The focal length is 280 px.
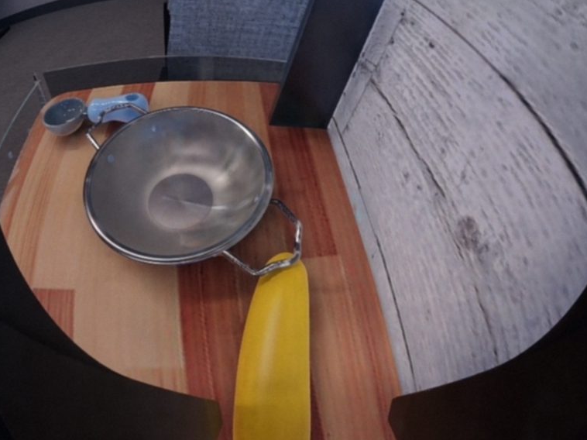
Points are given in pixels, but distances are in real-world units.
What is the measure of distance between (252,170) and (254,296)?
0.227ft

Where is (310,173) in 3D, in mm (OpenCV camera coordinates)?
(11, -30, 182)

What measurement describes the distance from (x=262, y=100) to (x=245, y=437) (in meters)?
0.22

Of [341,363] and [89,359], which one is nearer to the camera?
[89,359]

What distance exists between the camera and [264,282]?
0.12 metres

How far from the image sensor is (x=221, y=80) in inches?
8.37

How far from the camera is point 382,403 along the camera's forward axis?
0.12m

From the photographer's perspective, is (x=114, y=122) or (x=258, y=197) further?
(x=114, y=122)

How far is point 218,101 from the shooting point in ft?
0.65

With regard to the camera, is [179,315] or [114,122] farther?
[114,122]

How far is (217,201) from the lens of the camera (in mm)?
155

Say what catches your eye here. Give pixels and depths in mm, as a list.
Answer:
- silver metal bowl [183,214]: 146 mm

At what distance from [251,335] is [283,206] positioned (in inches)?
2.42

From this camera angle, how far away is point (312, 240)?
0.519 ft

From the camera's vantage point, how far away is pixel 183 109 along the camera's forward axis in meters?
0.15

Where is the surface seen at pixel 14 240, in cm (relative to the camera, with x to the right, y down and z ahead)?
(-16.8, 1.3, 10.9)

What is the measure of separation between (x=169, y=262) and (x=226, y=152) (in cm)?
8.1

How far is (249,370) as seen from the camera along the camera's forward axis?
0.10 m
